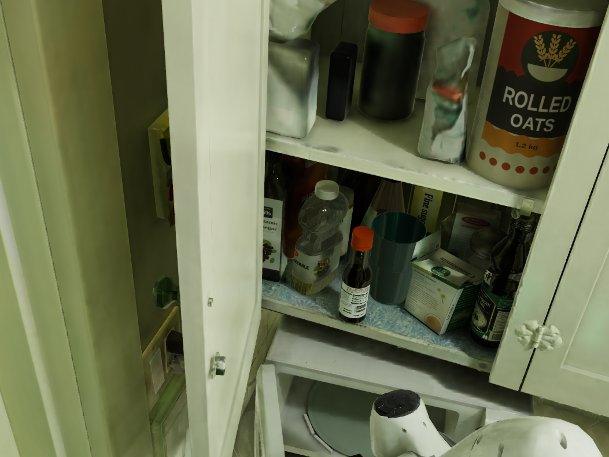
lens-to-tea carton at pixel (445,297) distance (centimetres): 106.8
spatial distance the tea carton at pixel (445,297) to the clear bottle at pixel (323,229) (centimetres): 21.5
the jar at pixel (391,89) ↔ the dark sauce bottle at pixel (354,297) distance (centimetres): 32.0
